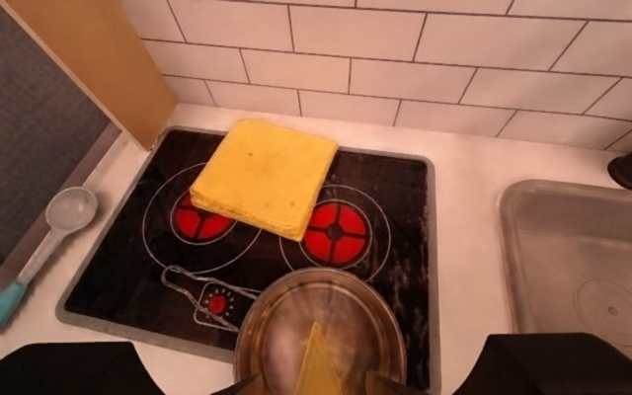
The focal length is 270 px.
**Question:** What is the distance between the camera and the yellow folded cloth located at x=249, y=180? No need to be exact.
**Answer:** approx. 9 in

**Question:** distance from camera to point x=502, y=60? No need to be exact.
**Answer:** approx. 8 in

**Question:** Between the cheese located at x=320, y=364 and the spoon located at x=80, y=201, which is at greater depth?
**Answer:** the spoon

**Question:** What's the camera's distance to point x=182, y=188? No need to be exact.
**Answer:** approx. 10 in

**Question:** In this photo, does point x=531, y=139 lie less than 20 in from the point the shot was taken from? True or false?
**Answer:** true

